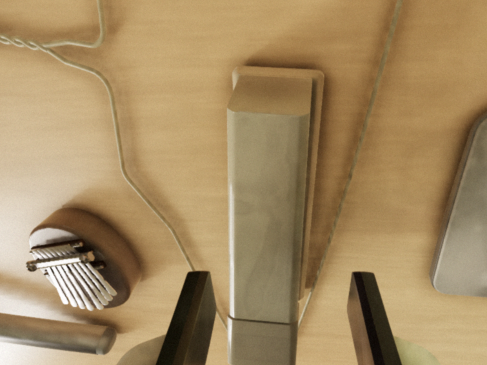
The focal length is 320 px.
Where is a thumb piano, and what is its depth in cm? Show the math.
Position in the image: (88, 256)
Opposite edges: (41, 222), (127, 300)
Size in pixels = √((127 - 41)² + (300 - 222)²) = 116 px
True size ≈ 6.7 cm
Depth = focal length × true size / size in pixels = 320 × 6.7 / 116 = 18.5 cm
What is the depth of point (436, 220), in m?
0.171
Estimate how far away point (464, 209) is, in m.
0.155
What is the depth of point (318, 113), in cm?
13.6
